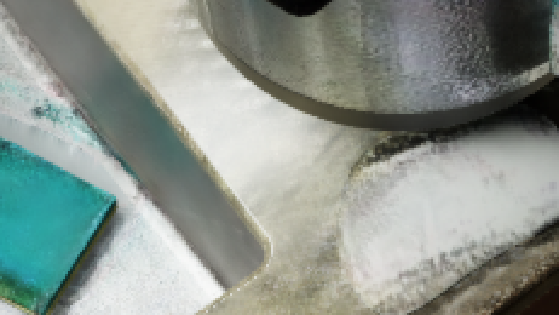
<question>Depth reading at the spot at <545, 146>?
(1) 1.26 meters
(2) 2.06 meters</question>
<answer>1</answer>
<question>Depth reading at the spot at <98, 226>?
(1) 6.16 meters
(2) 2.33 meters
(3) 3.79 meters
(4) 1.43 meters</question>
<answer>4</answer>
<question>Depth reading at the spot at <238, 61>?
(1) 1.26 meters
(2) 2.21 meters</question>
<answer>1</answer>
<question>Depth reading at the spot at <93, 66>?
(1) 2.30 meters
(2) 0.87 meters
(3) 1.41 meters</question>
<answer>3</answer>
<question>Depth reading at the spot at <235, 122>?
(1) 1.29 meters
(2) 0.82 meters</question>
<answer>1</answer>
